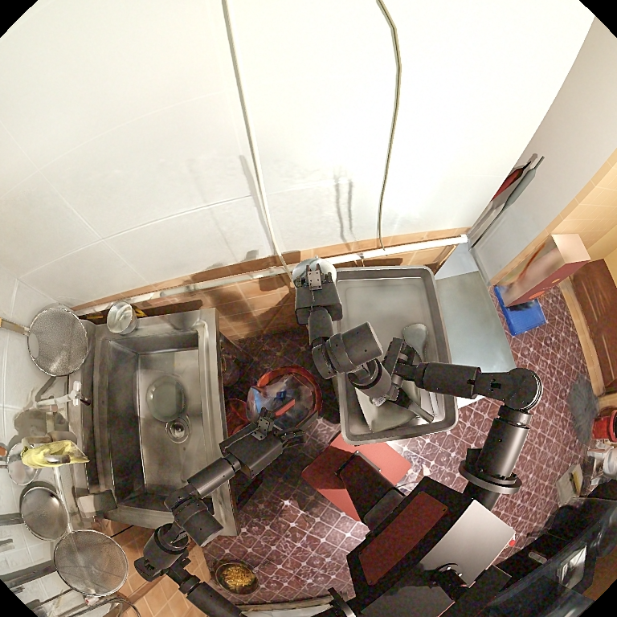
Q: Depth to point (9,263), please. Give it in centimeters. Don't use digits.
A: Fifty-four centimetres.
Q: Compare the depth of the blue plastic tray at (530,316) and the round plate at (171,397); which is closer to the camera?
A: The round plate.
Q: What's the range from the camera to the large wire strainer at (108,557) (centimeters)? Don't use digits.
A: Fifty-two centimetres.
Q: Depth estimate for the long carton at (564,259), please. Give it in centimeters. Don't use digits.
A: One hundred eleven centimetres.
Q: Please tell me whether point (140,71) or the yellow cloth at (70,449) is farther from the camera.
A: The yellow cloth at (70,449).
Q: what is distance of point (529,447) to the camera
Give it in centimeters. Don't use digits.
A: One hundred forty centimetres.
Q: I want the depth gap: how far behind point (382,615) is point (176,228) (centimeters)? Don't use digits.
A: Forty centimetres.
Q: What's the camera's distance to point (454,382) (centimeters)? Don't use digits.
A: Fifty-four centimetres.
